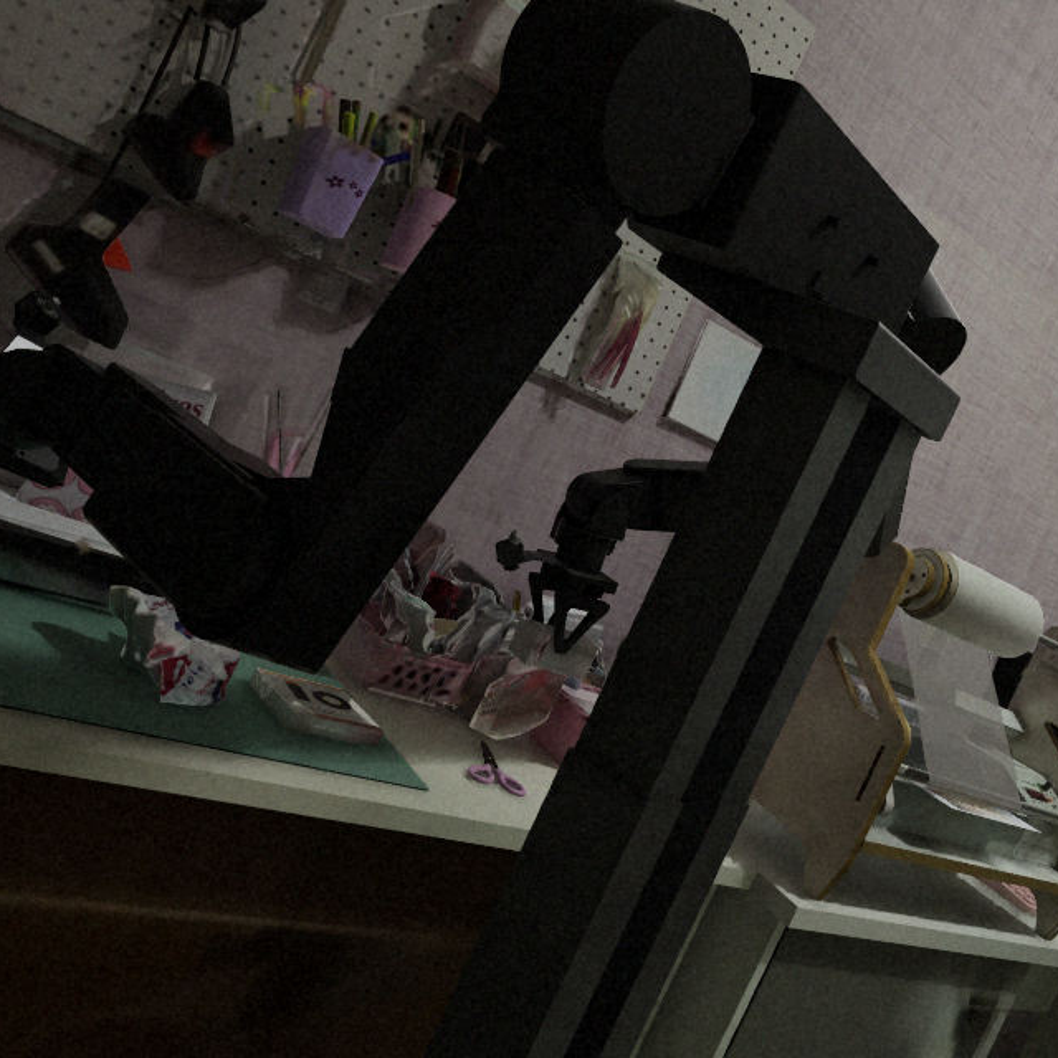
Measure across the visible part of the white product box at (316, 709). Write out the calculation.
Physical size ~ 12.2 cm
Endpoints: (257, 694), (376, 724)
Apparent size = sqrt((376 - 257)**2 + (724 - 694)**2) = 123 px
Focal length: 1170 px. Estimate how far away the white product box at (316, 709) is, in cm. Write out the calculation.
Distance from the camera = focal length * physical size / apparent size = 1170 * 12.2 / 123 = 116.0 cm
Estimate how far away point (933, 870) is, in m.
1.824
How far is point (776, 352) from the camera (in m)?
0.786
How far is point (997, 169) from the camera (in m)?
1.962
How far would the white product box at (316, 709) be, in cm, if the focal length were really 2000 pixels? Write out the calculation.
Distance from the camera = focal length * physical size / apparent size = 2000 * 12.2 / 123 = 198.4 cm
